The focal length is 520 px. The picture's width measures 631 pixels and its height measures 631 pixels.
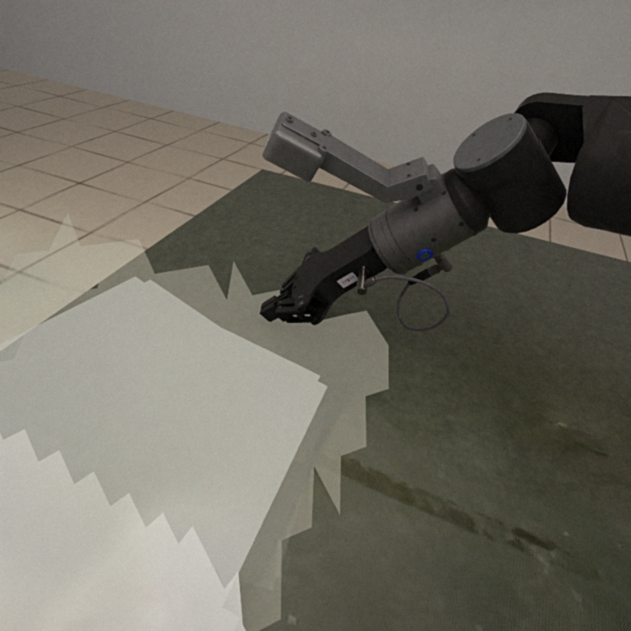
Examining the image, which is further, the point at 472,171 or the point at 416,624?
the point at 472,171

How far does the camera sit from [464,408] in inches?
18.62

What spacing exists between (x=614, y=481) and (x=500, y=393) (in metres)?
0.116

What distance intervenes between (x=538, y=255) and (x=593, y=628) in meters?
0.530

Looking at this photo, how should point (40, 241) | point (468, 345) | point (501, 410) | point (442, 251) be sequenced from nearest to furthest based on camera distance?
1. point (442, 251)
2. point (501, 410)
3. point (468, 345)
4. point (40, 241)

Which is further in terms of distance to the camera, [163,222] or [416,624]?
[163,222]

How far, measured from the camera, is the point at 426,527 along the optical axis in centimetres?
36.9

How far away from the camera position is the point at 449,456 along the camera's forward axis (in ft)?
1.395

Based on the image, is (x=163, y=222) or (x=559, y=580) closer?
(x=559, y=580)

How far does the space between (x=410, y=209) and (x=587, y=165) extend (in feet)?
0.436

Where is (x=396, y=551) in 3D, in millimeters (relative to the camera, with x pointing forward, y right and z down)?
(351, 54, 158)

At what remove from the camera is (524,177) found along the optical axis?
1.260ft

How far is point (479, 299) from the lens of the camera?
63.2cm

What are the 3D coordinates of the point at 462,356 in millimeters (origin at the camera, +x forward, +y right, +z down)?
(536, 151, 42)

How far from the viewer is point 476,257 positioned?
722 millimetres

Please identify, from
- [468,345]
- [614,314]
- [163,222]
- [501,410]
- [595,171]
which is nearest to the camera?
[595,171]

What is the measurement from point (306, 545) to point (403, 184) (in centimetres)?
27.2

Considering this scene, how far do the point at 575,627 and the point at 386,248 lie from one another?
293 mm

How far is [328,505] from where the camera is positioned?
37.4cm

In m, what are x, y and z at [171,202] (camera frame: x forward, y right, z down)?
(2.333, -0.642, -0.503)

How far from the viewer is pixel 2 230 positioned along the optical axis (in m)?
1.961

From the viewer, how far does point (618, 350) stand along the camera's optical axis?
579 mm

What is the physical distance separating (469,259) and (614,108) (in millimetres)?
361
